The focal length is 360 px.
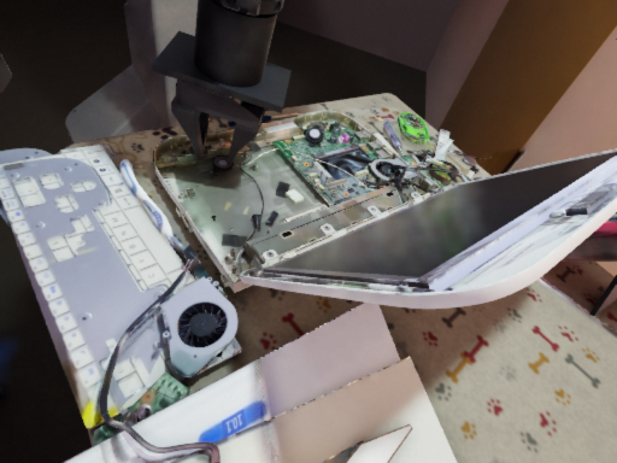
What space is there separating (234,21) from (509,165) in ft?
2.942

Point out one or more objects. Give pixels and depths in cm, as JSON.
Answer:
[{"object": "grey laptop fan", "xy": [188, 339], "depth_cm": 24.2}, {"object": "open white laptop", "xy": [374, 240], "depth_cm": 23.3}]

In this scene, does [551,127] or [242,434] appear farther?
[551,127]

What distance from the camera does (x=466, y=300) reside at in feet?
0.379

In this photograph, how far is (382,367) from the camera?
243mm

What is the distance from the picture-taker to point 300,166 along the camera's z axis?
15.87 inches

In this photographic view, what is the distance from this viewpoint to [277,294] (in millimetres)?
300

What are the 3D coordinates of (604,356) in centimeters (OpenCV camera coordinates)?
(27.2, 11.5, 32.9)

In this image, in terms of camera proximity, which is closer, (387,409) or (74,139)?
(387,409)

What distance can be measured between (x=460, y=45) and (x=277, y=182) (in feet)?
6.436

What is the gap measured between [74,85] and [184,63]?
1792 mm

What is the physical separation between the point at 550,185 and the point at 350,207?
6.82 inches

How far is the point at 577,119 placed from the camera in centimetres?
71.4

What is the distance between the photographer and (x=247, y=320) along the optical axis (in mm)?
279

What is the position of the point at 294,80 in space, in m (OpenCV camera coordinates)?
(-0.084, -0.915, 2.165)

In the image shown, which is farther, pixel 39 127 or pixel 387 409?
pixel 39 127

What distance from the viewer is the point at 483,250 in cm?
14.7

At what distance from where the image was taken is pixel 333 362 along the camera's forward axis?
0.767 ft
